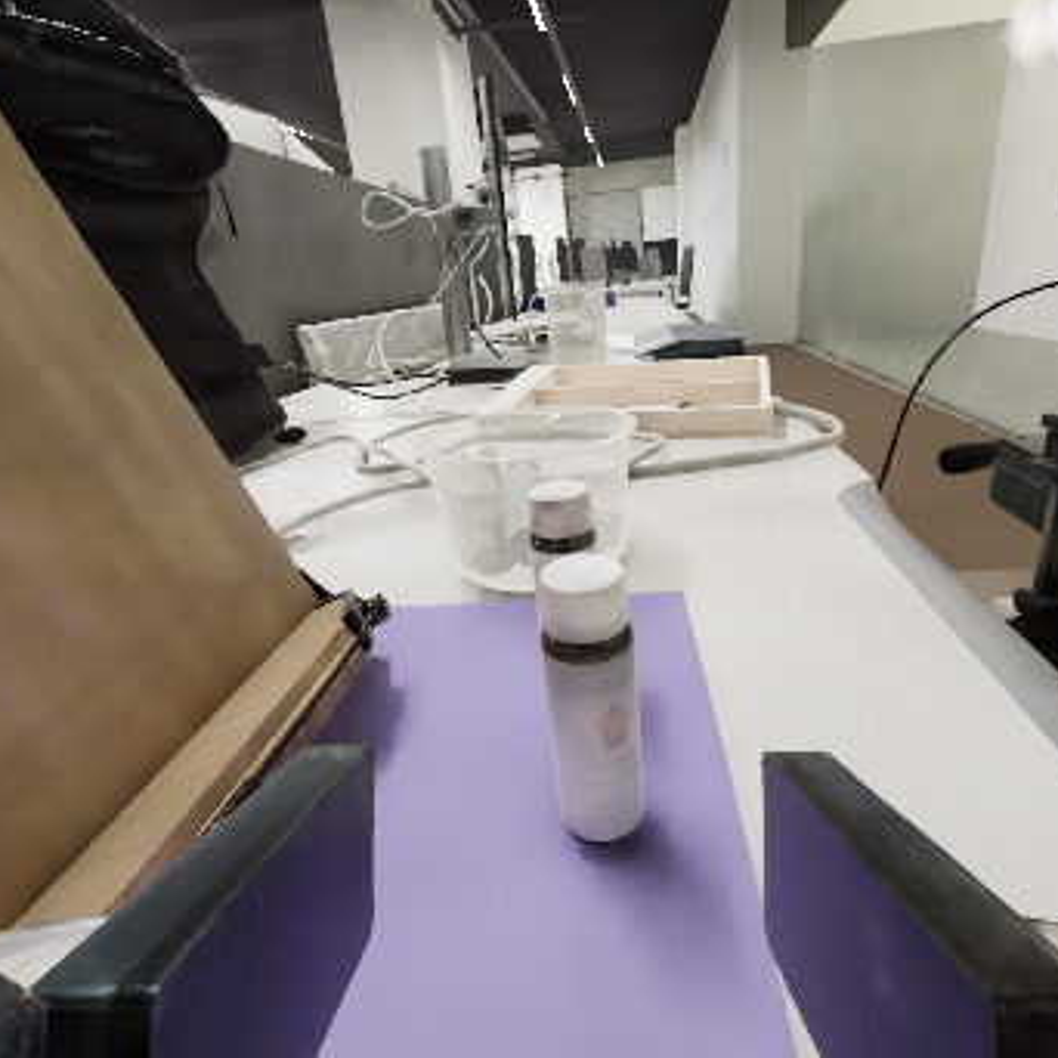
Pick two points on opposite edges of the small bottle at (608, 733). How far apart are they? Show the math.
Physical size ≈ 2.3 cm
Edge pixels: (551, 738), (640, 731)
Apparent size = √((640 - 551)² + (738 - 731)²) = 89 px
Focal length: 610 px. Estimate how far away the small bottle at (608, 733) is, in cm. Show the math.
Depth = focal length × physical size / apparent size = 610 × 2.3 / 89 = 15.8 cm
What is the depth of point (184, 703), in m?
0.18
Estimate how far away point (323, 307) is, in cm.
121.8
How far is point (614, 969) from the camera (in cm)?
13.6
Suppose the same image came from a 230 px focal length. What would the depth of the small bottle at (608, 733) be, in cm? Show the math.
Depth = focal length × physical size / apparent size = 230 × 2.3 / 89 = 5.9 cm
